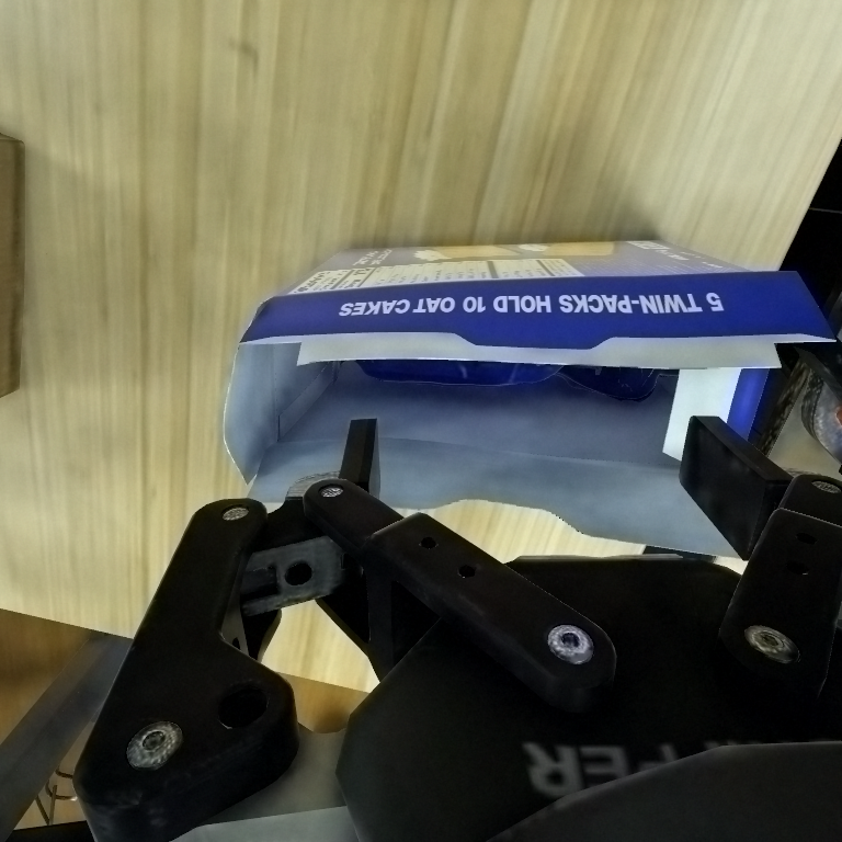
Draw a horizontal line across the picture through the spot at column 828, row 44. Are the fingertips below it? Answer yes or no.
Yes
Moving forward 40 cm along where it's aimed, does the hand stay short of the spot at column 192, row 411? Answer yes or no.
No
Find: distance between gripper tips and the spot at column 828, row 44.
10.0 in
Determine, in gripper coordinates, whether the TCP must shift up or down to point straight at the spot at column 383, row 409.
Down
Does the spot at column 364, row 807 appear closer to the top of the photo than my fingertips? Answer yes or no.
No
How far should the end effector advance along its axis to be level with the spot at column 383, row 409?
3.1 in
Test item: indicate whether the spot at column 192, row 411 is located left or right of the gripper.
Left
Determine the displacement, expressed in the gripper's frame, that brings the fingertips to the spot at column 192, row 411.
7.2 in to the left, 2.9 in down, 7.3 in forward
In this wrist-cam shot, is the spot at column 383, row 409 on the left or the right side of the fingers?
Left
